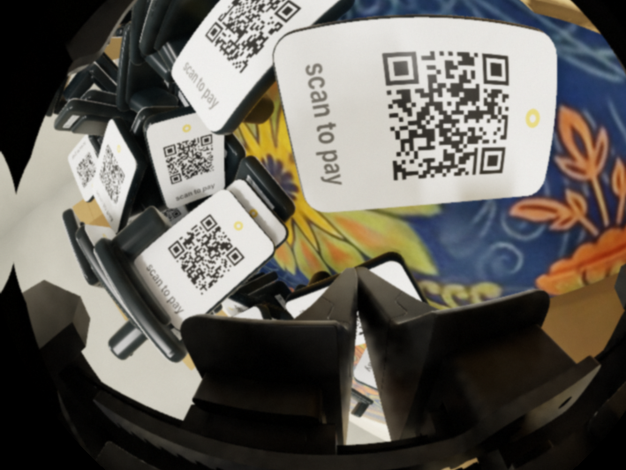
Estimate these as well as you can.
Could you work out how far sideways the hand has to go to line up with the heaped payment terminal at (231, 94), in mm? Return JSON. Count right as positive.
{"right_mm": -84}
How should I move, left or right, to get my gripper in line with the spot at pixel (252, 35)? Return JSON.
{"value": "left"}
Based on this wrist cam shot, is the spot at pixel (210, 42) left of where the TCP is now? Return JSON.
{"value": true}
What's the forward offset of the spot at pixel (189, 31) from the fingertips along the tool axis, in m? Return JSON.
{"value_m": 0.130}
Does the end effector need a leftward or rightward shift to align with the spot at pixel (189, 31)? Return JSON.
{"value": "left"}
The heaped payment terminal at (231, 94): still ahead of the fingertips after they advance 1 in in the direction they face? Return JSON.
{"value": true}
